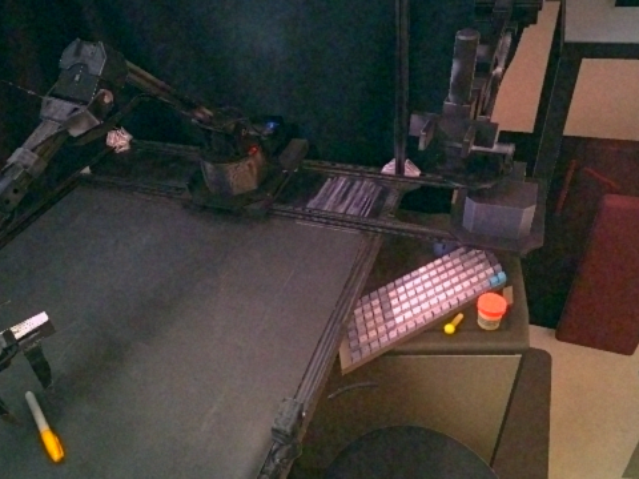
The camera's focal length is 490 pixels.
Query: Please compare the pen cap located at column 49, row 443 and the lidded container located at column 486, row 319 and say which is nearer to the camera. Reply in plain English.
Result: Looking at the pen cap located at column 49, row 443 and the lidded container located at column 486, row 319, what sits nearer the lens is the pen cap.
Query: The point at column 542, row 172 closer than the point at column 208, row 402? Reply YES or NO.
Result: NO
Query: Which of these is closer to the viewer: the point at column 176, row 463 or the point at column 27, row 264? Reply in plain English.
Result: When the point at column 176, row 463 and the point at column 27, row 264 are compared by distance to the camera, the closer is the point at column 176, row 463.
